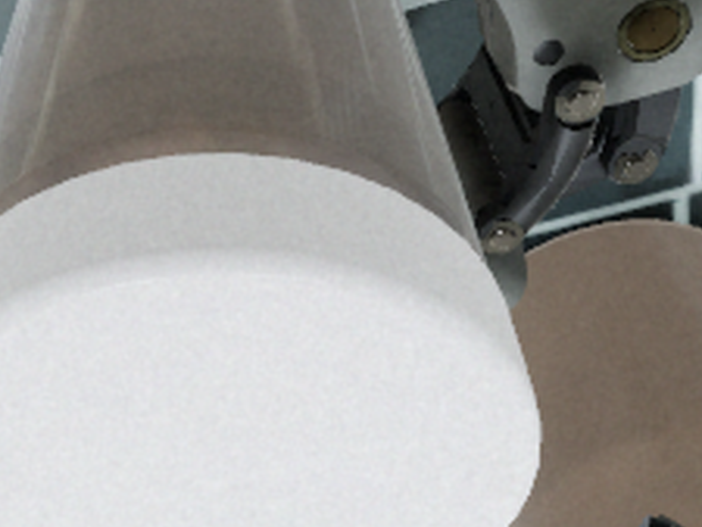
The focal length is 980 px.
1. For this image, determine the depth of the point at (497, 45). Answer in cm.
The depth is 19.6 centimeters.
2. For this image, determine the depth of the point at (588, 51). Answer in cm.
The depth is 18.2 centimeters.
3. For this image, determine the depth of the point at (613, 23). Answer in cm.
The depth is 17.9 centimeters.
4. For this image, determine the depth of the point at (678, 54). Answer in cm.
The depth is 18.5 centimeters.
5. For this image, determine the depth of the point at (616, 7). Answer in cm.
The depth is 17.7 centimeters.
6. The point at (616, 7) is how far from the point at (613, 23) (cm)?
Close to 0.3 centimeters.
